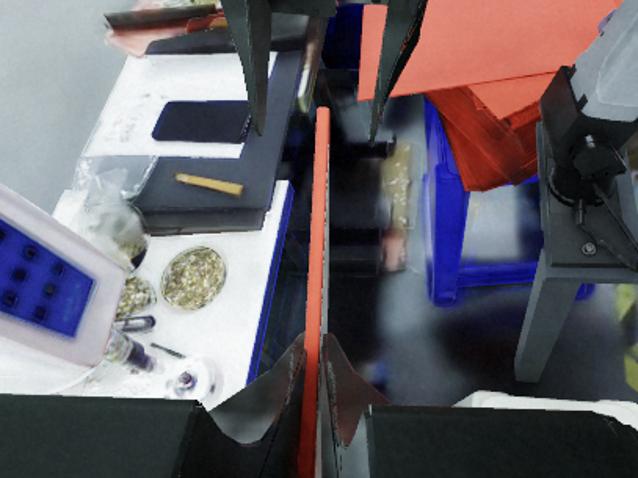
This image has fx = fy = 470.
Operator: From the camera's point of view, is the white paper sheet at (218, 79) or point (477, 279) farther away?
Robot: point (477, 279)
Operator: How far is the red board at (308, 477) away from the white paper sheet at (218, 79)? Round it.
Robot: about 79 cm
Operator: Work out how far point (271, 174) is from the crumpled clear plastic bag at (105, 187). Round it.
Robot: about 26 cm
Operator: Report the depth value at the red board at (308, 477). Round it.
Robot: about 11 cm
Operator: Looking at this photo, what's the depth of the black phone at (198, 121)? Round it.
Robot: about 76 cm
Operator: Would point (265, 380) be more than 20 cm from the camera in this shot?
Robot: no
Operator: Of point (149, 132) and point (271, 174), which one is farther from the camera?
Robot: point (149, 132)
